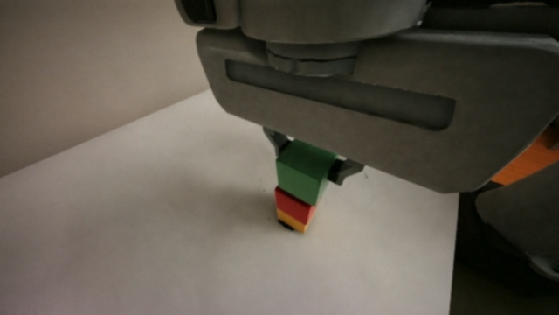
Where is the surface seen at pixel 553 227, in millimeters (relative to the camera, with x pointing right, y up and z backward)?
(398, -101, -239)

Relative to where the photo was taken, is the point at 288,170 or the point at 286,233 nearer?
the point at 288,170

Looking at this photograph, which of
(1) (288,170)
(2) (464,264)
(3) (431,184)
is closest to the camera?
(3) (431,184)

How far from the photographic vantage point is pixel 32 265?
0.769 ft

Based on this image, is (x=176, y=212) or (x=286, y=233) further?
(x=176, y=212)

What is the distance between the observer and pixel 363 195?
0.289 metres

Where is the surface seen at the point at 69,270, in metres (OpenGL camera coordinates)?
(-0.291, -0.157, -0.228)

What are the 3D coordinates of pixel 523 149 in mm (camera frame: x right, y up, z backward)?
(96, 3, -65)

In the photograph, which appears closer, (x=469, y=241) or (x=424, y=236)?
(x=424, y=236)

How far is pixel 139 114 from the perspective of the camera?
0.494 metres

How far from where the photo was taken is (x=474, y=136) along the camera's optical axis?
0.228 ft

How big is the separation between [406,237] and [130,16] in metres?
0.729

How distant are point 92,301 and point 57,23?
50.8cm

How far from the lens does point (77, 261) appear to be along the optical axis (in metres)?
0.236

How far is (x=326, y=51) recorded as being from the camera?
0.238ft

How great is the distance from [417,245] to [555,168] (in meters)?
0.241

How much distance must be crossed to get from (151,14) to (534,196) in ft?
2.823

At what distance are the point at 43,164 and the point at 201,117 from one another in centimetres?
35.6

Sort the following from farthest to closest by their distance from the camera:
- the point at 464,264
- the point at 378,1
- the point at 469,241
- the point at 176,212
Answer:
the point at 464,264, the point at 469,241, the point at 176,212, the point at 378,1

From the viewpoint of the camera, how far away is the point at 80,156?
39.3 centimetres

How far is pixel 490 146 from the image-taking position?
0.069 metres

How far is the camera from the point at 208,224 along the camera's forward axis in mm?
265

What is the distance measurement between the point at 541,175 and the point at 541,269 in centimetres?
14.4
